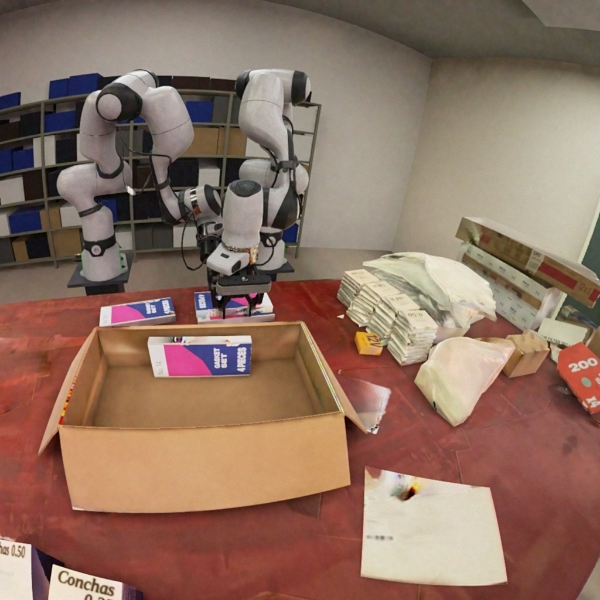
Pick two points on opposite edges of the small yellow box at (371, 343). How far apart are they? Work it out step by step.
Actual size ≈ 7.0 cm
Opposite edges: (355, 342), (381, 344)
Size in the image = √((381 - 355)² + (344 - 342)²) = 26 px
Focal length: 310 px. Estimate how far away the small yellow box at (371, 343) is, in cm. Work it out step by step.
Depth = focal length · actual size / size in the image = 310 · 7.0 / 26 = 83.5 cm
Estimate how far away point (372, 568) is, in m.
0.333
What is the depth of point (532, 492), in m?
0.435
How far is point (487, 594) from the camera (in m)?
0.268
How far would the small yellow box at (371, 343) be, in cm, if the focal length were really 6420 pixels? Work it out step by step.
Depth = focal length · actual size / size in the image = 6420 · 7.0 / 26 = 1728.5 cm
